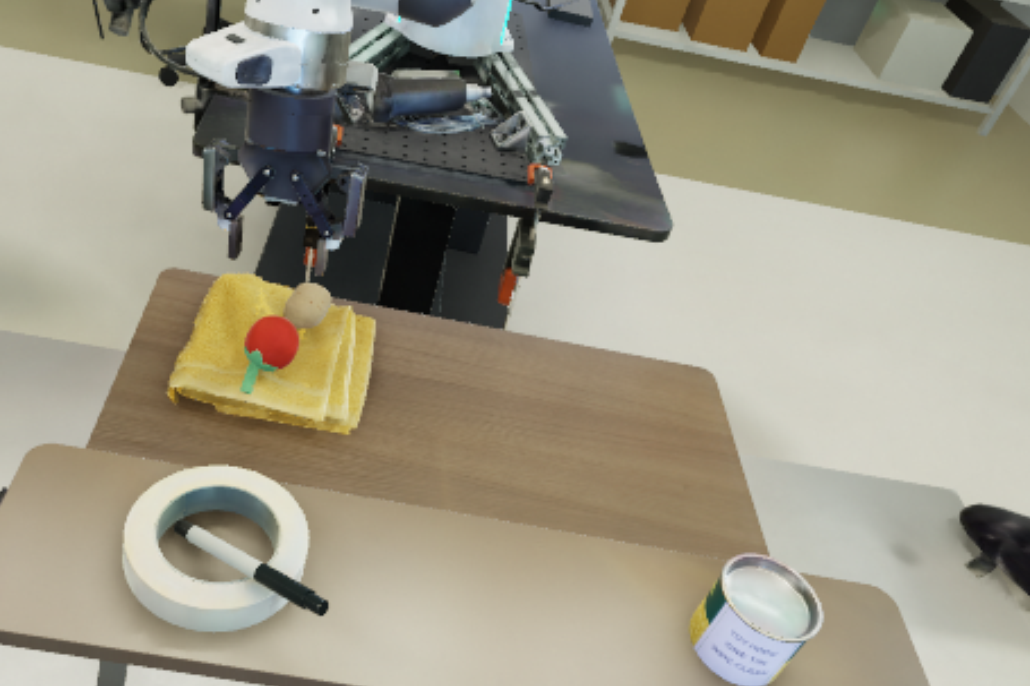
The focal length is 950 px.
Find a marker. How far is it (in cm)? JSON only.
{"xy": [198, 537], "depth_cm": 59.9}
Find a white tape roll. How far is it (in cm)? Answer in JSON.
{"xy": [227, 614], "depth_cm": 56.0}
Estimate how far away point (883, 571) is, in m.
1.893
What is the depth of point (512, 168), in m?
1.198
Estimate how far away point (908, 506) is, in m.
2.056
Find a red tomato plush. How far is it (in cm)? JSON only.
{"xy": [279, 340], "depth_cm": 87.9}
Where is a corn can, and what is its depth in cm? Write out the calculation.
Location: (757, 648)
Opposite edges: (708, 667), (796, 570)
Size in the image = sqrt((796 - 708)^2 + (667 - 570)^2) = 131 px
True size: about 8.5 cm
Depth = focal length * true size / size in the image = 950 * 8.5 / 131 = 61.6 cm
